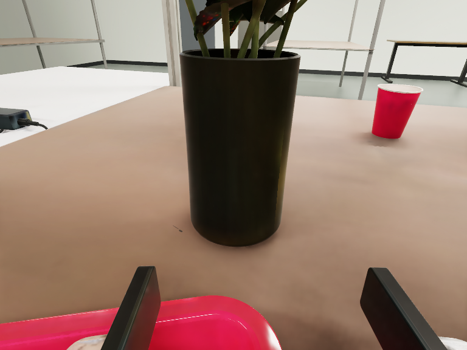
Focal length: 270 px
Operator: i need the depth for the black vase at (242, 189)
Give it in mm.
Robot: Depth: 218 millimetres.
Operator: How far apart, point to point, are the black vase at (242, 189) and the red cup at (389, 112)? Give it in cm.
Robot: About 40 centimetres.
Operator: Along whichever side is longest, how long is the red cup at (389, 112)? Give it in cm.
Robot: Approximately 11 centimetres.
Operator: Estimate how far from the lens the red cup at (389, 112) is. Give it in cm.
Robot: Roughly 48 centimetres.
